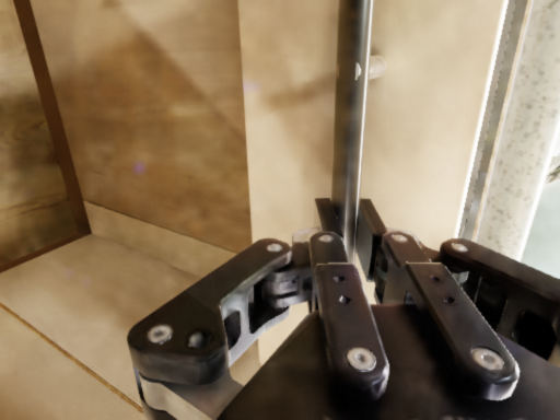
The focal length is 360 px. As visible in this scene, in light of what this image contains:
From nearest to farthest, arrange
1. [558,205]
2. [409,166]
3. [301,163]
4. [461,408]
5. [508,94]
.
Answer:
[461,408], [409,166], [301,163], [508,94], [558,205]

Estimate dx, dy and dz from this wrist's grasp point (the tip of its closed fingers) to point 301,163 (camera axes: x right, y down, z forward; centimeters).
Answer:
(-1.7, -2.9, 2.1)

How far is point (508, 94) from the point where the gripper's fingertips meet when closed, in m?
0.224

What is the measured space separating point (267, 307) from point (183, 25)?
43.0cm

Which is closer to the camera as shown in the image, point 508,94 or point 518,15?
point 508,94

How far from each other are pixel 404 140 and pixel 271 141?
71 mm

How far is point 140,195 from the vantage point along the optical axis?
62.8 centimetres

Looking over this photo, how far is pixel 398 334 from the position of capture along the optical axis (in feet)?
0.285

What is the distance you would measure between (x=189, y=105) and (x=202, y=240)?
21.2cm

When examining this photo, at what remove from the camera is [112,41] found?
0.525m

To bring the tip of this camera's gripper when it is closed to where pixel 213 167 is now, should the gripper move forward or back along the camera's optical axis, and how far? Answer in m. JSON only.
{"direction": "forward", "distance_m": 0.335}

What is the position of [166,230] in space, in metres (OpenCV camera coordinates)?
(-0.198, 0.035, 0.623)

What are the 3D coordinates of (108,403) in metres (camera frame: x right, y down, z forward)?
(-0.193, 0.218, 0.402)

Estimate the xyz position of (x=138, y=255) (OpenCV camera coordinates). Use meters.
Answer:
(-0.274, 0.088, 0.692)

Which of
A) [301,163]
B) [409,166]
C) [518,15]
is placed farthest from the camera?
[518,15]

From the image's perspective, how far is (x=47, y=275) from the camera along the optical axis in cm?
63.7

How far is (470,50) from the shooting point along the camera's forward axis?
5.25 inches

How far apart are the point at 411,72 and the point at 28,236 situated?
87.2 cm

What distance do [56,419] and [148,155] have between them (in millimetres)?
368

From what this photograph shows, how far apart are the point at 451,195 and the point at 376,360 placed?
4.25 inches

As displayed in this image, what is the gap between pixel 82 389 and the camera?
41.9 cm

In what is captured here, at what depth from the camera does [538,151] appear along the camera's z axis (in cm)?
26.9

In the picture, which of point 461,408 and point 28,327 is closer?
point 461,408

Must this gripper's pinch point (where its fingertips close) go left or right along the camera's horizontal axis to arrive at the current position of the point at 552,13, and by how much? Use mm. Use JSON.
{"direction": "right", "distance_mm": 153}

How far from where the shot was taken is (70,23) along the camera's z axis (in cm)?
56.2

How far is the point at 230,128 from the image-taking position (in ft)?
1.523

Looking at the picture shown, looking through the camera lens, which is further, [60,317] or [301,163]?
[60,317]
